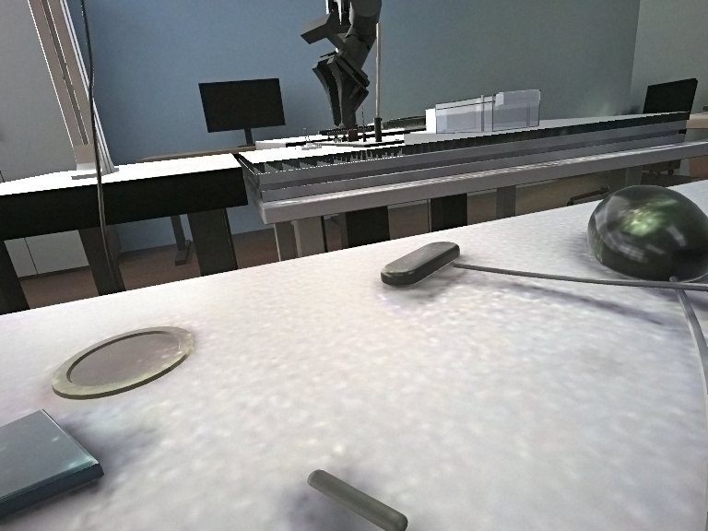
Query: which is deeper the clear container @ (525, 112) or the dark rounded bar @ (407, 273)
Result: the clear container
Query: which is deeper the point at (100, 414) or the point at (167, 325)
Result: the point at (167, 325)
Query: which is deeper the flat rectangular block @ (64, 468) or the point at (479, 374)
Result: the point at (479, 374)
